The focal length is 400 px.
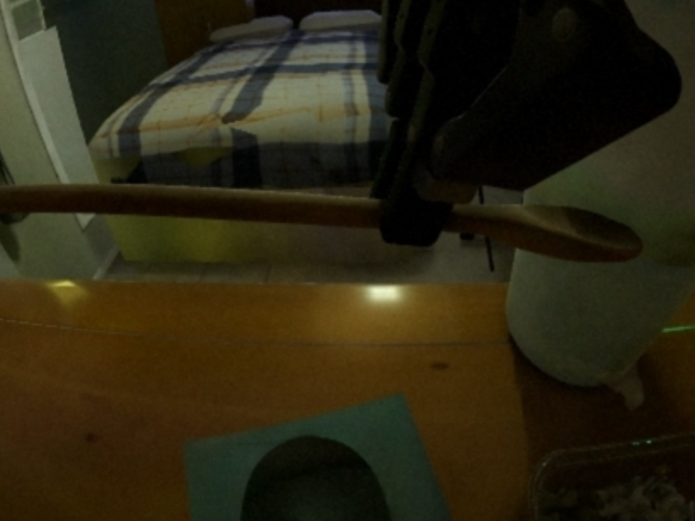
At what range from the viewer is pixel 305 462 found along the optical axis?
0.699 ft

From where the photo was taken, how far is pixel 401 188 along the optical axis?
12.6cm

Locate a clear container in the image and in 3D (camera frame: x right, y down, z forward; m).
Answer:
(600, 470), at (0.182, 0.148, 0.218)

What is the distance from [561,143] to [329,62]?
6.523 ft

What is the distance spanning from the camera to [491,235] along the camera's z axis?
0.154 meters

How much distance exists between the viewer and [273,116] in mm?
1388

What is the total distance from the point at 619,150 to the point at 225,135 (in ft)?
4.691

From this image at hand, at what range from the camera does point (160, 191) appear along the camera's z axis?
4.90 inches

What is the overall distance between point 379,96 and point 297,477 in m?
1.426

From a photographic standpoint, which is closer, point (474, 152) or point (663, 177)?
point (474, 152)

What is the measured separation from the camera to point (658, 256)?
0.197 m

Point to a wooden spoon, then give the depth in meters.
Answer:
[184, 205], 0.126 meters

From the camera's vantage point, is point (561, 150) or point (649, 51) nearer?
point (649, 51)

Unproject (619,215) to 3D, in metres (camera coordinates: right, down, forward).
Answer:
(0.161, -0.026, 0.198)

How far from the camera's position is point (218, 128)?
1400mm

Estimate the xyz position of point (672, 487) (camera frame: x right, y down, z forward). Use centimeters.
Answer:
(25.4, 17.3, 20.2)

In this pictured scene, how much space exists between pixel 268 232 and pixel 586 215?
1.581 meters

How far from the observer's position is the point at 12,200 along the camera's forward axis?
0.360 ft

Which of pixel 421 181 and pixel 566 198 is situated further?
pixel 566 198
